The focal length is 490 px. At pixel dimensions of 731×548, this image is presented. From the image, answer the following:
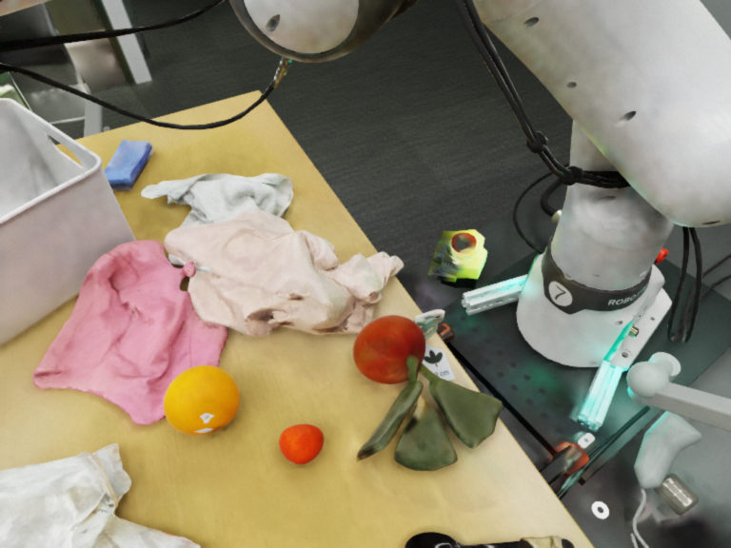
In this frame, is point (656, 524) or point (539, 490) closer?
point (539, 490)

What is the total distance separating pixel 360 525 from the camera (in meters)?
0.470

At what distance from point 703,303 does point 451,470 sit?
19.14 inches

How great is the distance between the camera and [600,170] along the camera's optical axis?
0.498m

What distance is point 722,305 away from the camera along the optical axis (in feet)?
2.327

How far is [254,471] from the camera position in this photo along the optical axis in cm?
50.7

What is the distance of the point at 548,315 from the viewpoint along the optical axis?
62.1 centimetres

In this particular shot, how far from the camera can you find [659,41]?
0.332 metres

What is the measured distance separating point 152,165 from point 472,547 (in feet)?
2.552

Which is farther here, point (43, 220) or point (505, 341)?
point (505, 341)

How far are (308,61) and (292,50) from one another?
0.015 metres

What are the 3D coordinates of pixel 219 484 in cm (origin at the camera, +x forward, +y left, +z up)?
(50.0, 15.0, -21.6)

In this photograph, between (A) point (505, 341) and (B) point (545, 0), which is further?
(A) point (505, 341)

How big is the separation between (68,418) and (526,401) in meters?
0.548

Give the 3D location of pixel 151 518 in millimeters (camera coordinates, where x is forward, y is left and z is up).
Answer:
(481, 211, -242)

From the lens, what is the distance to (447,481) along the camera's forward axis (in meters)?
0.493

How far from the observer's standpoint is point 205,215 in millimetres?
753
